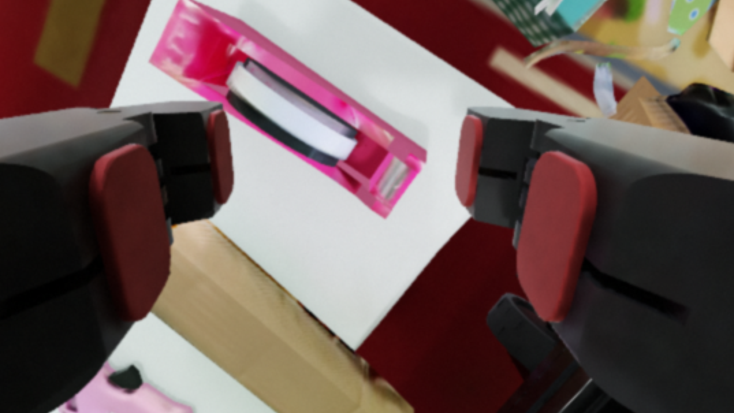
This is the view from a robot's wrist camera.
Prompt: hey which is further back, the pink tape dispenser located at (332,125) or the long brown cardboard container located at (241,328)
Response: long brown cardboard container

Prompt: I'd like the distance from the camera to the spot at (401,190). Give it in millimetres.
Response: 240

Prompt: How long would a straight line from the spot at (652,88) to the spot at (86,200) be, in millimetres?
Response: 618

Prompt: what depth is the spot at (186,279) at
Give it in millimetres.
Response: 288

